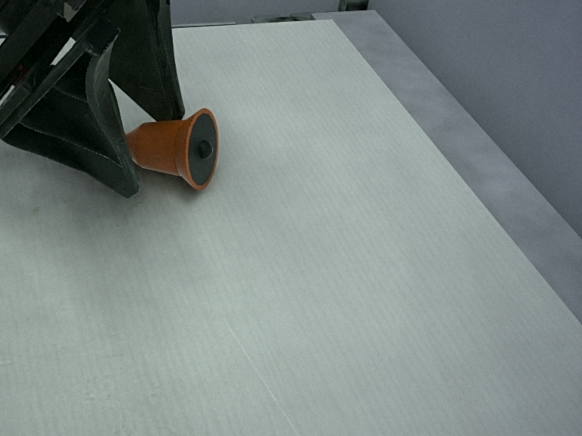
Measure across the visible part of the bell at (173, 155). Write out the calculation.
Physical span: about 4.8 cm
Edge pixels: (138, 164), (218, 145)
Span in the image = sqrt((218 - 138)^2 + (164 - 145)^2) = 82 px
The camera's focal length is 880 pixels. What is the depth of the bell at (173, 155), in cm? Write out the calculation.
Depth = focal length * physical span / span in the image = 880 * 4.8 / 82 = 51.5 cm
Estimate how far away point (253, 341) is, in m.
0.411
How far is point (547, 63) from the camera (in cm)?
50.3
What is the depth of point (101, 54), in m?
0.374
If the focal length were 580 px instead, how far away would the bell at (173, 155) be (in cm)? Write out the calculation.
Depth = focal length * physical span / span in the image = 580 * 4.8 / 82 = 34.0 cm
